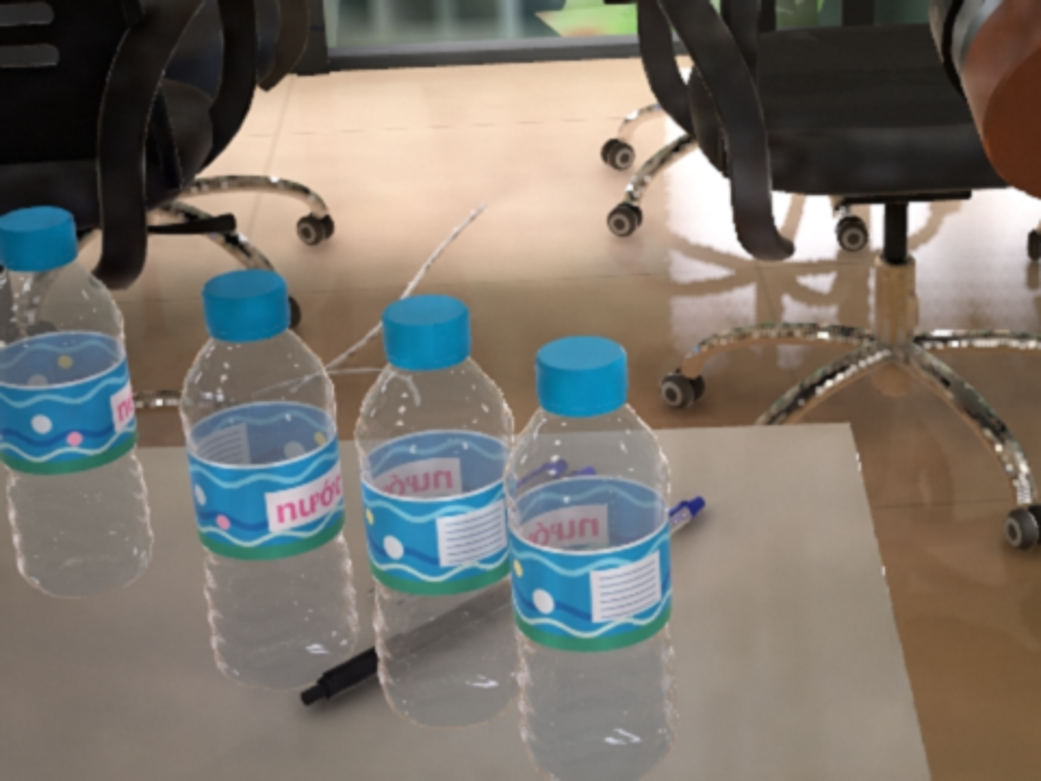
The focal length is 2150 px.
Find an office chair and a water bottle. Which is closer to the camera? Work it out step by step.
Office chair: pixel (896, 107), depth: about 238.5 cm
Water bottle: pixel (567, 604), depth: about 73.8 cm
Compare the depths: 73.8 < 238.5
Answer: water bottle
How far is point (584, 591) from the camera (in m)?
0.73
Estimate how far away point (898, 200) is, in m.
2.50
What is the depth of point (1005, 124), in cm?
101.4
